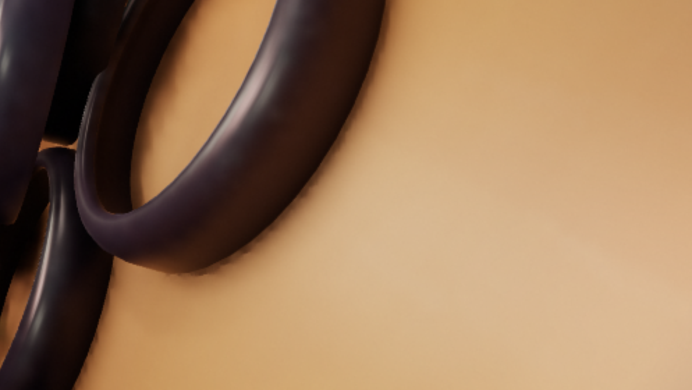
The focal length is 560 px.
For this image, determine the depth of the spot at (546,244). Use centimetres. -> 5.6 centimeters
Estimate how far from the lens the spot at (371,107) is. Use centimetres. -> 7.7 centimeters
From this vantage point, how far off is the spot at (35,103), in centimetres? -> 10.4 centimeters
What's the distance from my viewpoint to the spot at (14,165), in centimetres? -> 10.8 centimeters
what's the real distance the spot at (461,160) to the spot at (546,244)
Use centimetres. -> 1.3 centimeters
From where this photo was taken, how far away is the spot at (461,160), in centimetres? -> 6.5 centimeters
